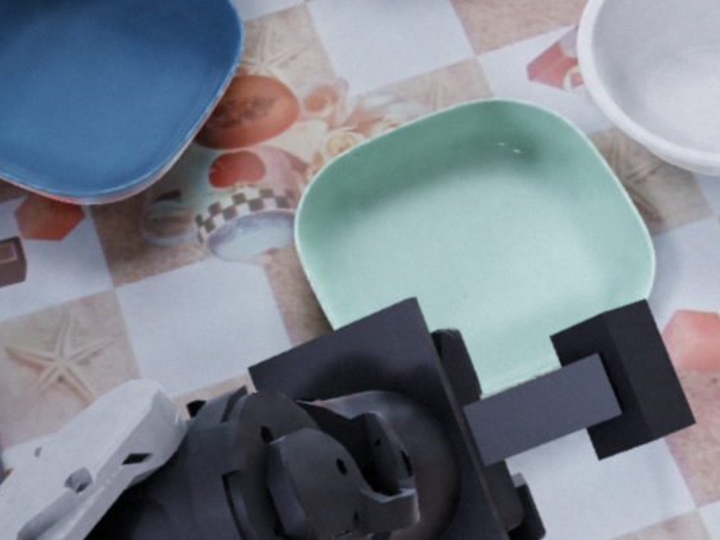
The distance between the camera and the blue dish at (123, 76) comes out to eighty-nine centimetres.
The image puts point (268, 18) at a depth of ninety centimetres.
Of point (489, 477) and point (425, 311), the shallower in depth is point (489, 477).
